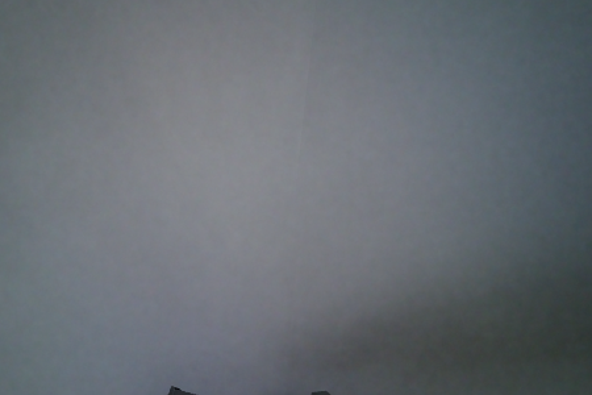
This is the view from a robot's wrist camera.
What forward advance puts the fingertips level with the spot at pixel (441, 212)? Round it.
1 cm
What forward advance puts the fingertips level with the spot at pixel (434, 252)? Round it.
1 cm
How far am I from the spot at pixel (34, 109), measured at the fingertips?
(a) 6 cm
(b) 16 cm
(c) 28 cm
(d) 10 cm
a
does the gripper need to shift right to line up with the spot at pixel (441, 212)
(a) No
(b) Yes
b
